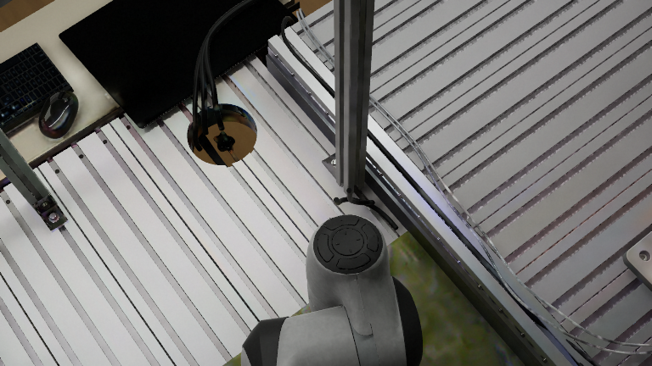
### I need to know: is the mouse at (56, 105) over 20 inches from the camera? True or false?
True

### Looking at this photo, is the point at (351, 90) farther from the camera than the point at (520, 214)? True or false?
False

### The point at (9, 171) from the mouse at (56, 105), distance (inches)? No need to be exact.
7 inches

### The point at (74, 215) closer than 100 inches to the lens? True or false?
True

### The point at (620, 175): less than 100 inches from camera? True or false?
True

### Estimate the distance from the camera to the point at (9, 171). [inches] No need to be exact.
44 inches

